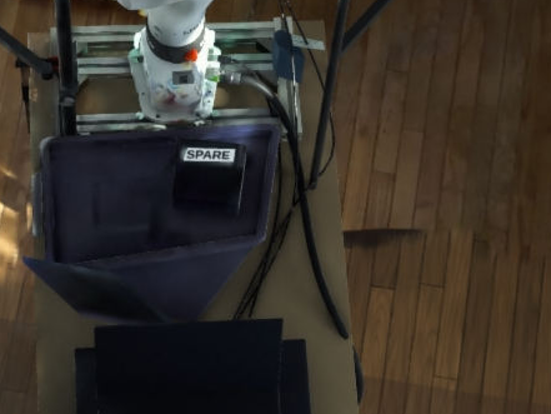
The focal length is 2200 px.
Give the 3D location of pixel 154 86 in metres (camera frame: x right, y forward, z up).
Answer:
(-0.240, 4.353, 0.237)

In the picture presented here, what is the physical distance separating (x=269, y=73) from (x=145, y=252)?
52.9cm

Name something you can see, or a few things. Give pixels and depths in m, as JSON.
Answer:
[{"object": "box", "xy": [196, 188], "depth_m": 4.141}]

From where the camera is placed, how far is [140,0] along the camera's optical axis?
4.103 metres

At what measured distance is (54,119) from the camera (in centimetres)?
439.9

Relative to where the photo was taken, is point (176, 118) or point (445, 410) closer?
point (176, 118)

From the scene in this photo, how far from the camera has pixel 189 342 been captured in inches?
156.61

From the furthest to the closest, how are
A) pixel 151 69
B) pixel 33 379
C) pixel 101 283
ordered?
1. pixel 33 379
2. pixel 151 69
3. pixel 101 283

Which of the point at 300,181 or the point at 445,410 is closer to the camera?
the point at 300,181

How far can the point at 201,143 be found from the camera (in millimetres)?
4181

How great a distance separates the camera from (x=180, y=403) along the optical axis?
13.428 ft

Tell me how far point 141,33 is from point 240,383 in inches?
29.78

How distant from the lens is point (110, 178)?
13.836ft

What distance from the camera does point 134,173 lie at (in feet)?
13.861

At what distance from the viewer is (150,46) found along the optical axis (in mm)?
4335

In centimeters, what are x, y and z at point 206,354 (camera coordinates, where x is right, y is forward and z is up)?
(-12.5, 401.3, -26.9)

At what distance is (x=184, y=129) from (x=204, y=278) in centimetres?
29.0

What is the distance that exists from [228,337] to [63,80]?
0.581 m
